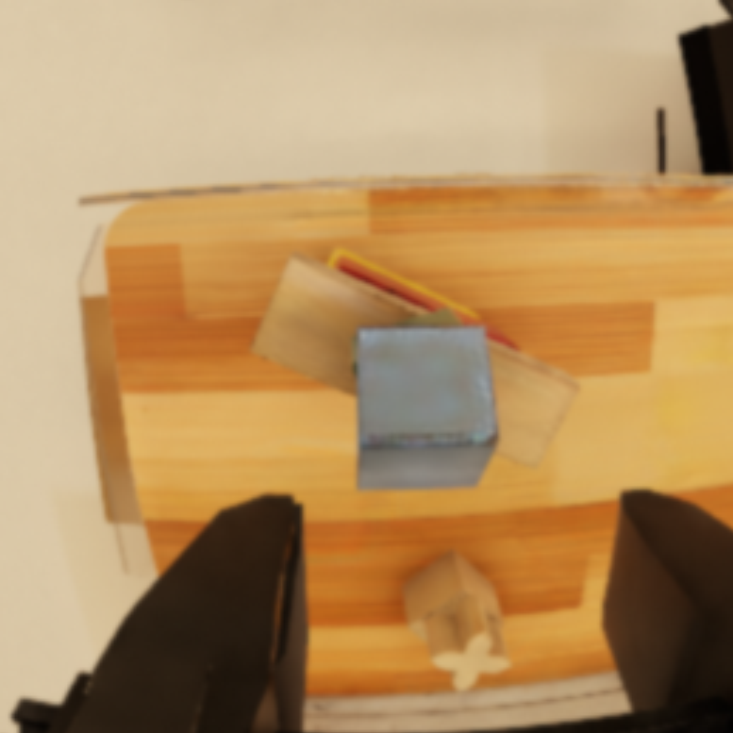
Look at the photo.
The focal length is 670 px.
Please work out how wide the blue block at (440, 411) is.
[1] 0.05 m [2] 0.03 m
2

